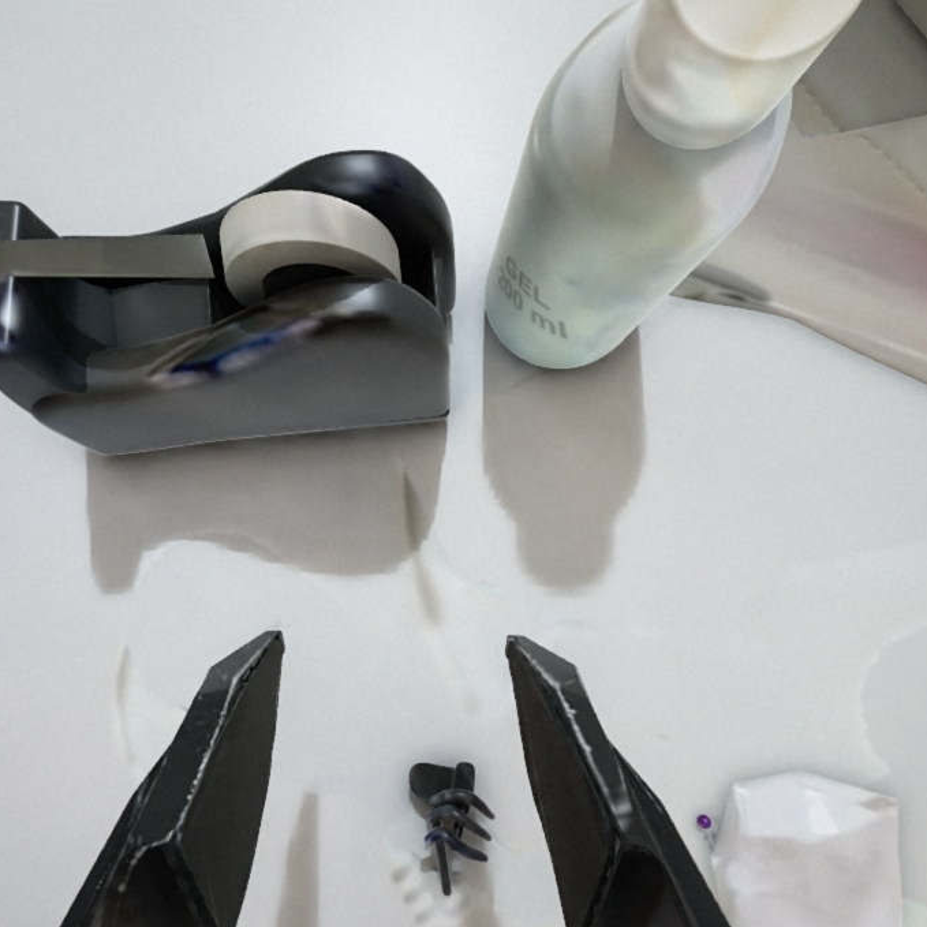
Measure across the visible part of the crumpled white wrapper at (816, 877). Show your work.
Real span ≈ 6.2 cm
Endpoints: (714, 882), (899, 874)
Span in pixels = √((899 − 714)² + (882 − 874)²) = 185 px
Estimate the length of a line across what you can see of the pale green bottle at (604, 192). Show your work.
Real span ≈ 5.3 cm
Endpoints: (524, 146), (709, 253)
Span in pixels = √((709 − 524)² + (253 − 146)²) = 214 px
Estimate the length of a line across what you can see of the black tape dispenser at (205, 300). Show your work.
Real span ≈ 6.9 cm
Endpoints: (197, 218), (220, 440)
Span in pixels = √((220 − 197)² + (440 − 218)²) = 223 px
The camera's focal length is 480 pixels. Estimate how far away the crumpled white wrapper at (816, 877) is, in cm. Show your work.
Distance = focal length × real span / span in pixels = 480 × 6.2 / 185 = 16.1 cm
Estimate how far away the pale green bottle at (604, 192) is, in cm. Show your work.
Distance = focal length × real span / span in pixels = 480 × 5.3 / 214 = 11.9 cm
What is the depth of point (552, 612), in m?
0.183
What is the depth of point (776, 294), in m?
0.185
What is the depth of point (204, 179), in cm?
19.2
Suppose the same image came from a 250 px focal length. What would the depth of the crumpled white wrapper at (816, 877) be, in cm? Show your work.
Distance = focal length × real span / span in pixels = 250 × 6.2 / 185 = 8.4 cm
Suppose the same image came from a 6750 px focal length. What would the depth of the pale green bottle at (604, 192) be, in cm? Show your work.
Distance = focal length × real span / span in pixels = 6750 × 5.3 / 214 = 167.2 cm
